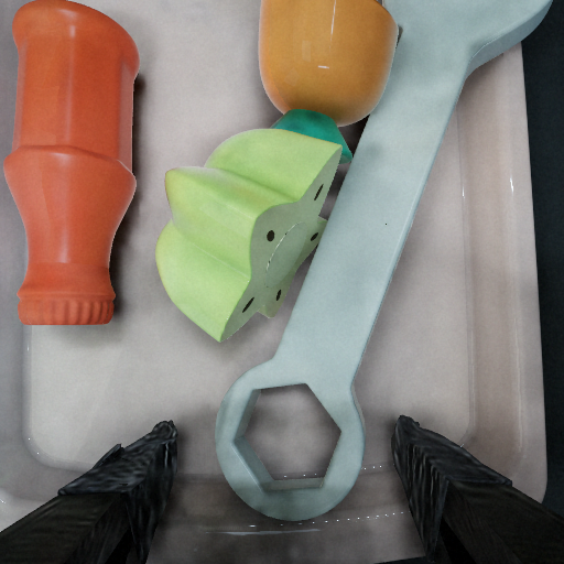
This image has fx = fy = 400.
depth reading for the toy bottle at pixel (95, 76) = 0.09 metres.
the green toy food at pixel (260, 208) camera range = 0.07 metres.
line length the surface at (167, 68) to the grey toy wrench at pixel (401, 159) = 0.07 metres.
